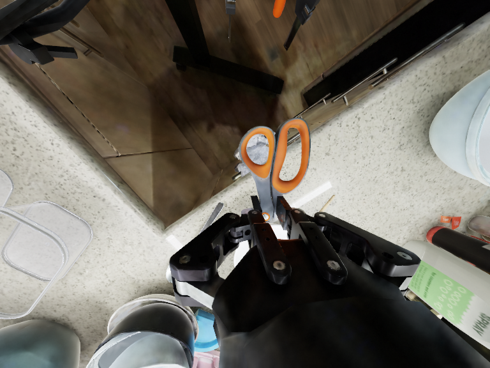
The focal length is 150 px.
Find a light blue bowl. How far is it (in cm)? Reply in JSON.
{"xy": [457, 122], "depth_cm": 20.0}
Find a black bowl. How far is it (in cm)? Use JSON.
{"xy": [147, 320], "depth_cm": 25.7}
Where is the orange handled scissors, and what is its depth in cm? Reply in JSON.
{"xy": [267, 188], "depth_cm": 15.9}
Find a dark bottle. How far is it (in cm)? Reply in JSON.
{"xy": [480, 258], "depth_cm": 25.2}
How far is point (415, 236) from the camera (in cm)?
32.6
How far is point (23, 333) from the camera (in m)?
0.270
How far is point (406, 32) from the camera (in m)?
0.415
